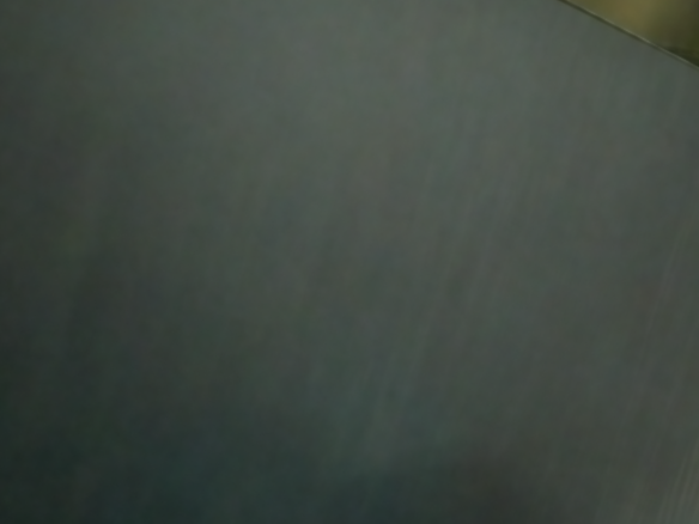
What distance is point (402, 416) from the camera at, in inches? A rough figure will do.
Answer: About 8 in
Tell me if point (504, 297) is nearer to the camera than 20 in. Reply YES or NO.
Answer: YES
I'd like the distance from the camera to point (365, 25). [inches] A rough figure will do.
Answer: About 7 in
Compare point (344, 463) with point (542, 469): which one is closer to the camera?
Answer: Point (344, 463)
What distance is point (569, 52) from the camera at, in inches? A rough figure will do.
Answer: About 8 in
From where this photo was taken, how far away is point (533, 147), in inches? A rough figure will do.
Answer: About 8 in
